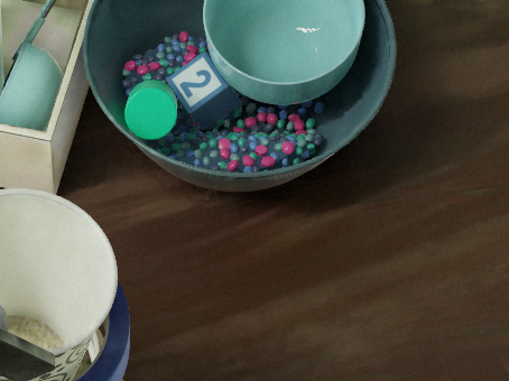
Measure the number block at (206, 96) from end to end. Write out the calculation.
Physical size ≈ 3.8 cm
Edge pixels: (184, 65), (222, 117)
Size in the image = √((222 - 184)² + (117 - 65)²) = 64 px
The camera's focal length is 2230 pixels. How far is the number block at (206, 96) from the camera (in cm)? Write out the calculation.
Depth = focal length × physical size / size in the image = 2230 × 3.8 / 64 = 132.4 cm
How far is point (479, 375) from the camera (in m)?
1.22
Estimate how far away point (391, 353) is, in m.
1.23
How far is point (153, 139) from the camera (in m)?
1.23
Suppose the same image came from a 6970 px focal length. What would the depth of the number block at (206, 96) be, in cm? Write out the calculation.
Depth = focal length × physical size / size in the image = 6970 × 3.8 / 64 = 413.8 cm
